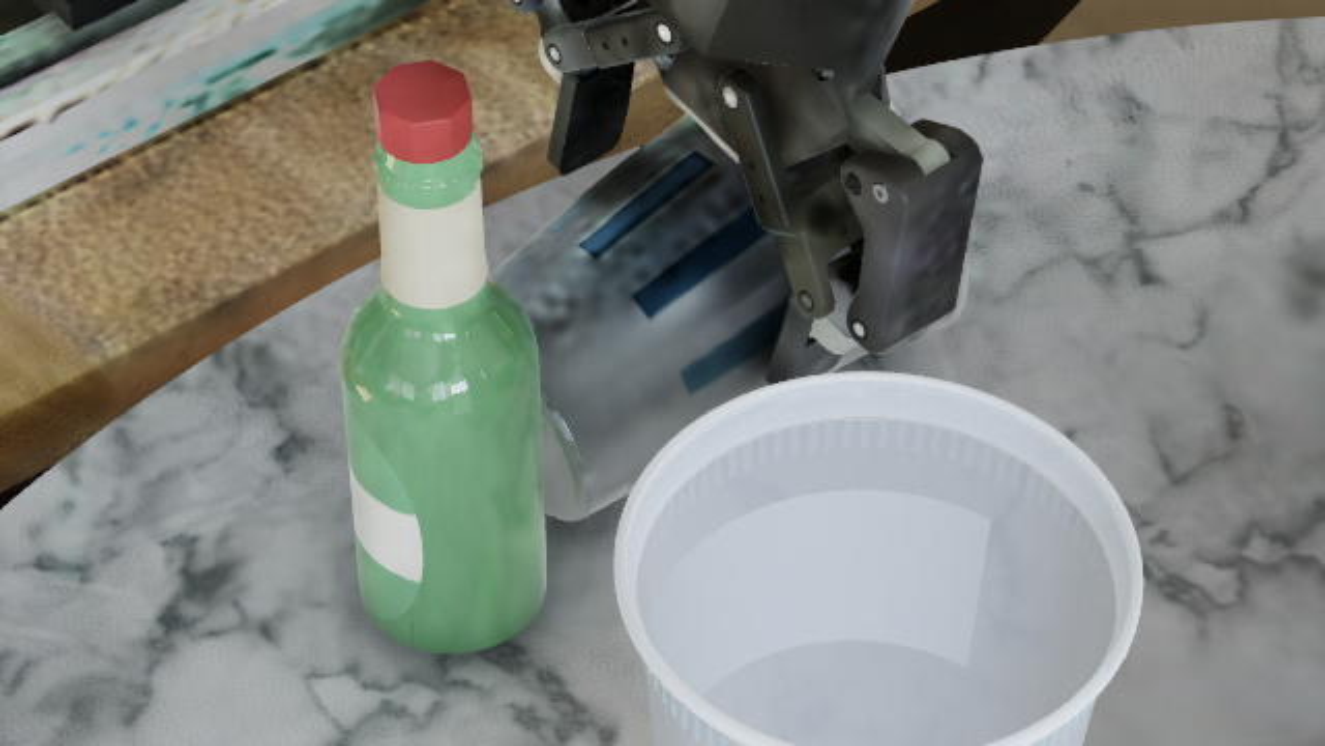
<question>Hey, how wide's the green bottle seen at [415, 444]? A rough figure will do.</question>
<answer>To grasp the green bottle seen at [415, 444], the gripper must open about 5 cm.</answer>
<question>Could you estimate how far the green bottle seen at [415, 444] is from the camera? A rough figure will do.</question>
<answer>The green bottle seen at [415, 444] is at a depth of 96 cm.</answer>
